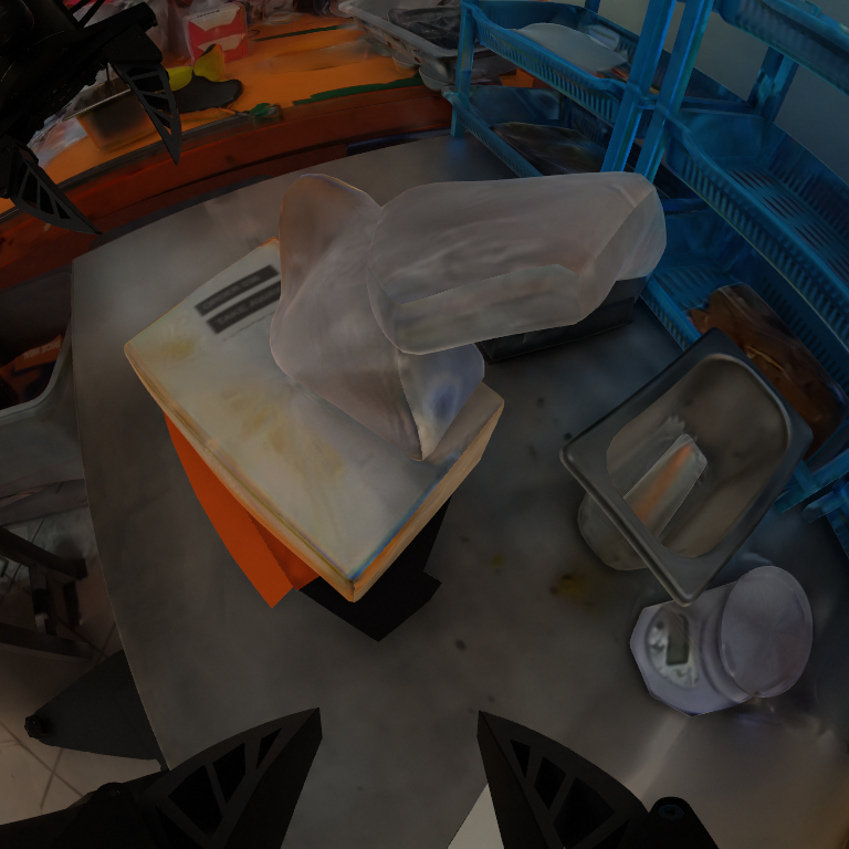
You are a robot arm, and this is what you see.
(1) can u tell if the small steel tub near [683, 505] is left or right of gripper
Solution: Right.
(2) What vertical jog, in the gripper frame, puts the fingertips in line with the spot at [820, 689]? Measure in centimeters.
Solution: Down by 13.1 cm.
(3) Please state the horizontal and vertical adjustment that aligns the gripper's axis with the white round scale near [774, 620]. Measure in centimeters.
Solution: Right by 26.0 cm, down by 5.3 cm.
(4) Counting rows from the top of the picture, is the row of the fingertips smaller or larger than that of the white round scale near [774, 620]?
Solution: Larger.
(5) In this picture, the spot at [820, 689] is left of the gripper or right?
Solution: Right.
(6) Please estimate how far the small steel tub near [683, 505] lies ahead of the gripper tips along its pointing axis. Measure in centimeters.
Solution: 21.5 cm.
